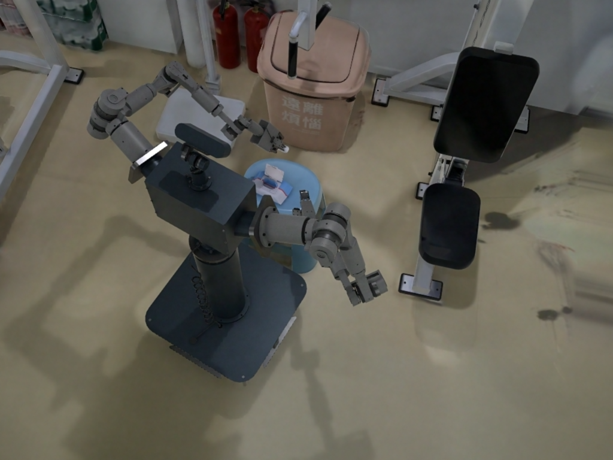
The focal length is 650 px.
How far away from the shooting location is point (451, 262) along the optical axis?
2452 millimetres

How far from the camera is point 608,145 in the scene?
11.288 feet

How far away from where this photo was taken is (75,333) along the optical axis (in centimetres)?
289.3

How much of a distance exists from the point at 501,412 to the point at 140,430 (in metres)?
1.541

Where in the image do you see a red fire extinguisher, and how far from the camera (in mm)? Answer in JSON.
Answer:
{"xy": [226, 54], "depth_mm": 3481}

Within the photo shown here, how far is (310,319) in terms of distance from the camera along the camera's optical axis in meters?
2.956

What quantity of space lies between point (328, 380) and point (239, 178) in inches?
51.41

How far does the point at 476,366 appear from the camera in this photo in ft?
9.456

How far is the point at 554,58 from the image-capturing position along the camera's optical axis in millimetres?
3214

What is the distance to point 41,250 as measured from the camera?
10.069 feet

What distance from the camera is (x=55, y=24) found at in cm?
349.2

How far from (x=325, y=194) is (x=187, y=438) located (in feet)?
4.351

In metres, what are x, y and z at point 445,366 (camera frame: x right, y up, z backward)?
(0.616, -0.608, -2.876)

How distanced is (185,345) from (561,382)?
165.0 cm

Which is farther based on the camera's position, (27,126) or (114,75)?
(114,75)

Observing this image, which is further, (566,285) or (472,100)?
(566,285)

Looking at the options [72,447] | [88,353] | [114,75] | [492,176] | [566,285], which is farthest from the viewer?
[114,75]

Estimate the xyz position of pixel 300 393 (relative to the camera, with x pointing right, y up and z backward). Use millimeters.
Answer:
(-27, -709, -2803)
